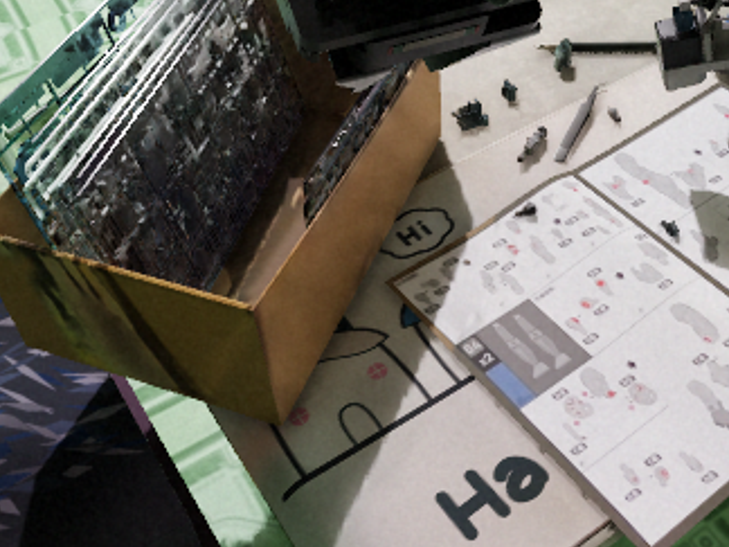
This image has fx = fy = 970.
Is the spot at pixel x=1, y=113 out past 0.4 meters from the camera?
Yes.
Distance of the spot at pixel x=57, y=192 from the lens? Answer in a sentence.
In camera coordinates, the spot at pixel x=57, y=192 has a depth of 0.582 meters.
Camera-wise, the parts runner @ x=111, y=138 or the spot at pixel x=95, y=478, which is closer? Answer in a sentence.
Of the parts runner @ x=111, y=138 and the spot at pixel x=95, y=478, the one in front from the camera's view is the parts runner @ x=111, y=138.
i need the depth for the open instruction booklet @ x=716, y=316
Answer in a sentence.
The estimated depth of the open instruction booklet @ x=716, y=316 from the camera is 0.643 meters.
What's the distance to the gray plastic runners @ x=196, y=57 from the camera position? Answer in a sentence.
Measured from the camera, the gray plastic runners @ x=196, y=57 is 0.669 meters away.
camera to the spot at pixel x=383, y=460 distance pls
Answer in a sentence.
The spot at pixel x=383, y=460 is at a depth of 0.607 meters.
Please report the distance between the lens and the spot at pixel x=59, y=318. Answer in a sentence.
The camera sees the spot at pixel x=59, y=318 at a depth of 0.632 meters.
